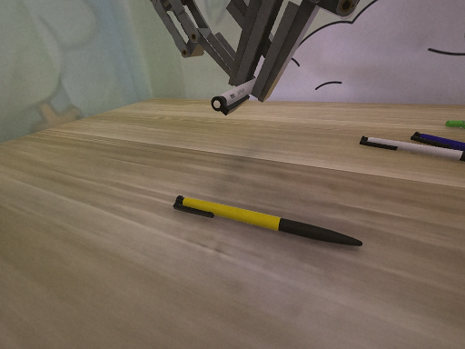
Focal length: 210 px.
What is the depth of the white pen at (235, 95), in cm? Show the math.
Real size ≈ 1.3 cm
Endpoints: (232, 89), (240, 105)
Size in pixels = √((240 - 232)² + (105 - 89)²) = 18 px
Depth = focal length × real size / size in pixels = 210 × 1.3 / 18 = 15.2 cm
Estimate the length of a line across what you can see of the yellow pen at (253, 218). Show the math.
Real size ≈ 14.1 cm
Endpoints: (175, 202), (362, 242)
Size in pixels = √((362 - 175)² + (242 - 202)²) = 191 px
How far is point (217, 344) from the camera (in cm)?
9.6
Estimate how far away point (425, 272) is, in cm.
11.8
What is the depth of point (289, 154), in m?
0.256
